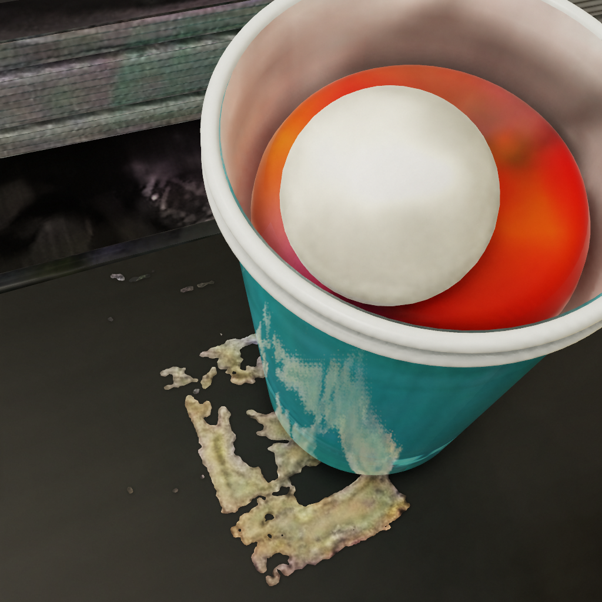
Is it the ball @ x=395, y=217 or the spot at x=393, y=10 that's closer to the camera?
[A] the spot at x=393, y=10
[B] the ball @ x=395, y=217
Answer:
B
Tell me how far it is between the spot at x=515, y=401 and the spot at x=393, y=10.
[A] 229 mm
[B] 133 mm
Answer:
B
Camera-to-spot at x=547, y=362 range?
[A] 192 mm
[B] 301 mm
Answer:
B
